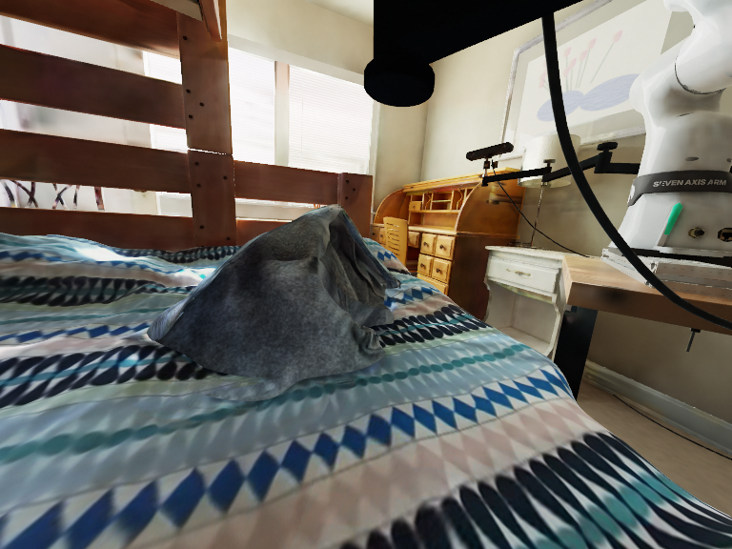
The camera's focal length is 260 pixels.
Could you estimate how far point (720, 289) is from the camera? Approximately 311mm
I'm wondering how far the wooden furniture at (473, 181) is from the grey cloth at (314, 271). Approximately 1862mm
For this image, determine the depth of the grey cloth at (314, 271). Approximately 337mm
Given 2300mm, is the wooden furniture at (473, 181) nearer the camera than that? Yes
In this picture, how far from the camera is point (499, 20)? Approximately 88mm
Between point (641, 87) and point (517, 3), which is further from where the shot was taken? Point (641, 87)
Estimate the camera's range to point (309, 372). Approximately 302mm
